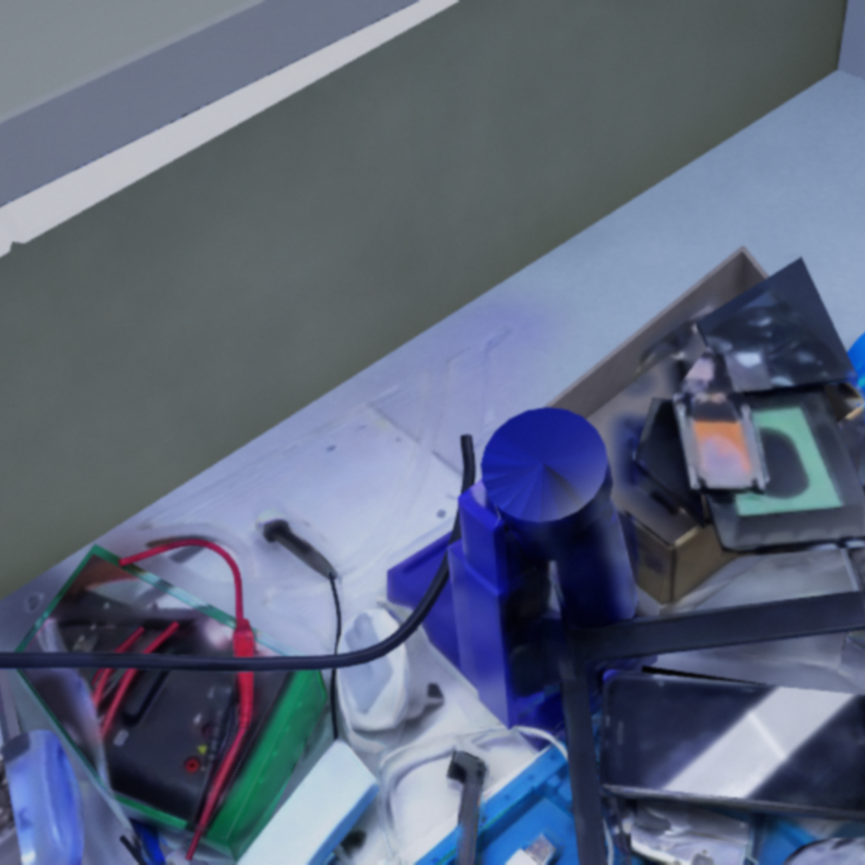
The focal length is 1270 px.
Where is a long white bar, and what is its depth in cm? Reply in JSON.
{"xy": [304, 820], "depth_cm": 59.4}
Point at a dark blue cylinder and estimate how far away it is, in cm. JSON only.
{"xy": [541, 577], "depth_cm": 58.4}
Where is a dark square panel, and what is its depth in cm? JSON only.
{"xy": [772, 475], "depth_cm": 63.7}
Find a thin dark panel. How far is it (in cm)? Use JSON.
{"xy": [741, 334], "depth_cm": 71.0}
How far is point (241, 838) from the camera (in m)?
0.597
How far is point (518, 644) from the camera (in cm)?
59.7
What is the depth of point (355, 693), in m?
0.649
